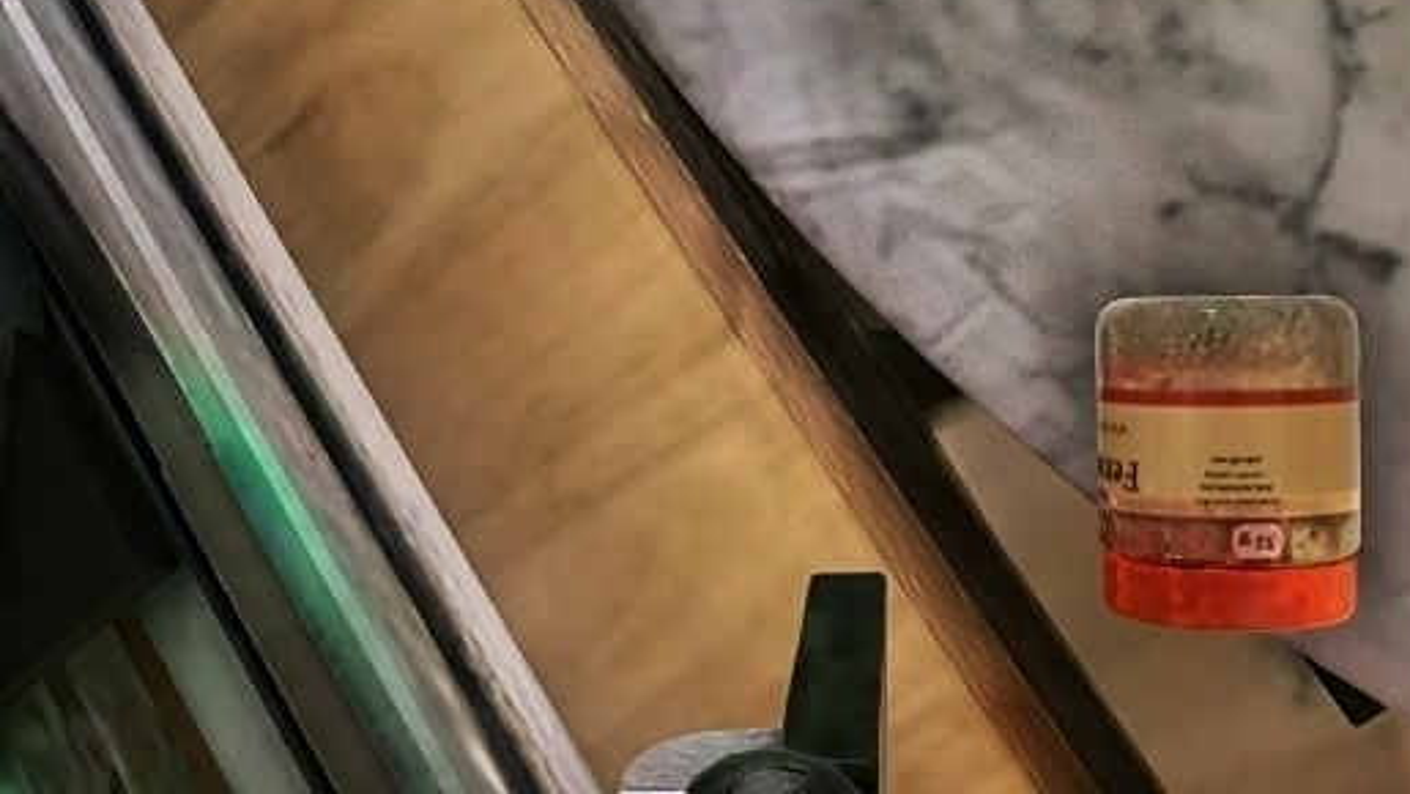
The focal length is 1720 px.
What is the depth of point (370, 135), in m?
0.328
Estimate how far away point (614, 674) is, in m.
0.308
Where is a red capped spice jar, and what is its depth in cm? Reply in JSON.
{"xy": [1260, 458], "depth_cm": 27.9}
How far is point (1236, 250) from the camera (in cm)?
32.3
